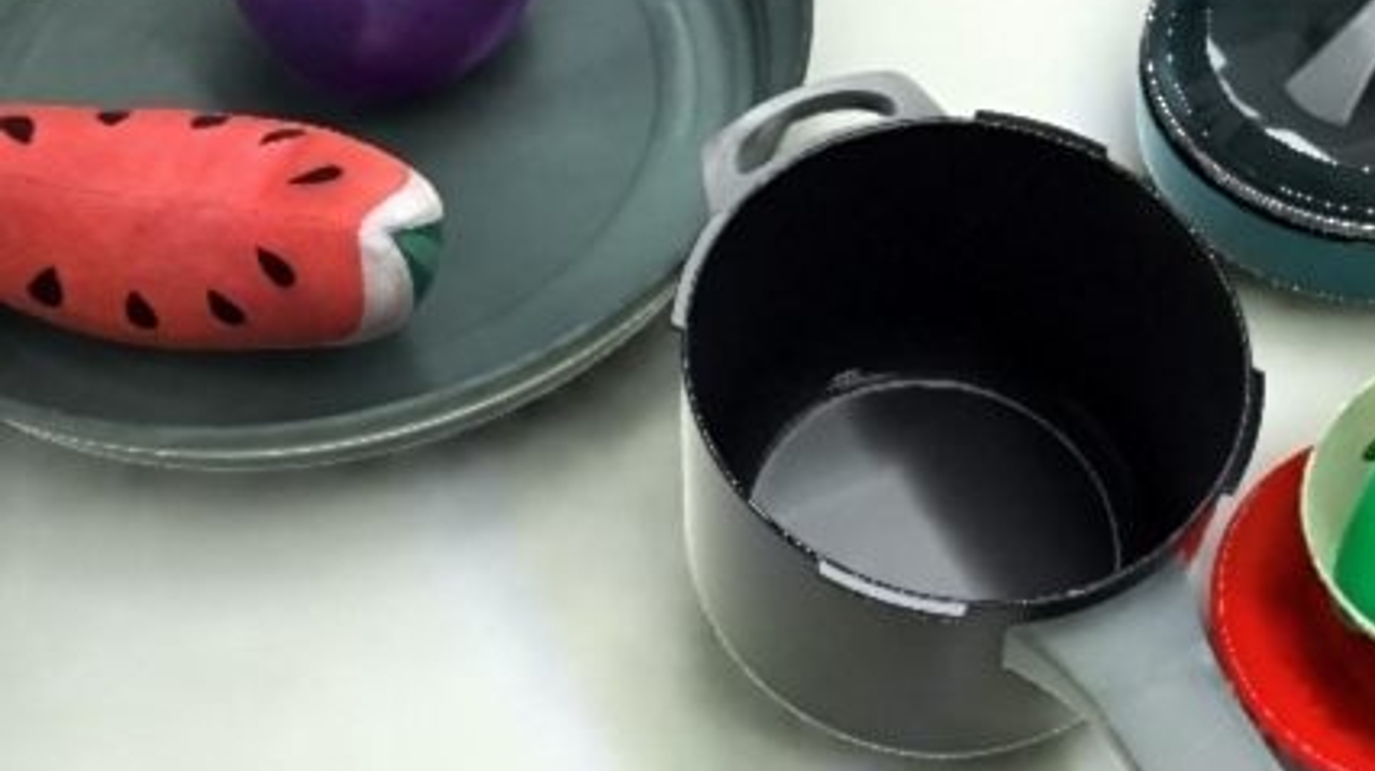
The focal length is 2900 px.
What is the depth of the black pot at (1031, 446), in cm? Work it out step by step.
Real span ≈ 13.3 cm
Edge pixels: (936, 103), (1006, 748)
Span in pixels = √((1006 - 936)² + (748 - 103)²) = 649 px
Depth = focal length × real span / span in pixels = 2900 × 13.3 / 649 = 59.4 cm
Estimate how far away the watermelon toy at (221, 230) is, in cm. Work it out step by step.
Real span ≈ 5.2 cm
Edge pixels: (218, 348), (224, 116)
Span in pixels = √((224 - 218)² + (348 - 116)²) = 232 px
Depth = focal length × real span / span in pixels = 2900 × 5.2 / 232 = 65.0 cm
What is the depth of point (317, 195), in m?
0.626
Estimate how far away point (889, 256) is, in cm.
63.6
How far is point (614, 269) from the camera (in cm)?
68.4
